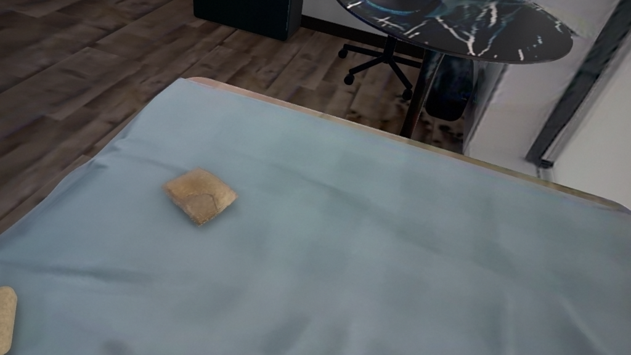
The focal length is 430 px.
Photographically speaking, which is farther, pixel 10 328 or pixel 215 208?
pixel 215 208

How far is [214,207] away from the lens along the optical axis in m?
0.53

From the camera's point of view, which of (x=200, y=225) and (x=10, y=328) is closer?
(x=10, y=328)

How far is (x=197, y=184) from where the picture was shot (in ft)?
1.80

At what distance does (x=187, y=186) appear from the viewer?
0.54 meters

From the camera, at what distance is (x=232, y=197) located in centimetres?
54.0

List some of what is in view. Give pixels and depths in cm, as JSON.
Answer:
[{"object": "tan brown block", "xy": [203, 203], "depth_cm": 52.5}]

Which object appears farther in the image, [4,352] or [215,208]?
[215,208]

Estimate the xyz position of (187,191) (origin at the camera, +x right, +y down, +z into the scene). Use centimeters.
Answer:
(-16.0, 1.7, 53.4)

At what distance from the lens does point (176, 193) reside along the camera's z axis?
529 millimetres

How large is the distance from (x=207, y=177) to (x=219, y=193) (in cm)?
3.6

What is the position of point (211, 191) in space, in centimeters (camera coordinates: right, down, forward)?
(-13.1, 1.7, 53.9)

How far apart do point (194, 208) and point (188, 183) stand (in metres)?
0.05

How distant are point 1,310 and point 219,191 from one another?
247 mm

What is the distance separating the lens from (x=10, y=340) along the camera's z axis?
0.38 meters

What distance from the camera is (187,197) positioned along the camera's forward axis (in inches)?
20.66

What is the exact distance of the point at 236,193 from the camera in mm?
546

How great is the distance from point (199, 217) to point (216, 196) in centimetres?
3.7
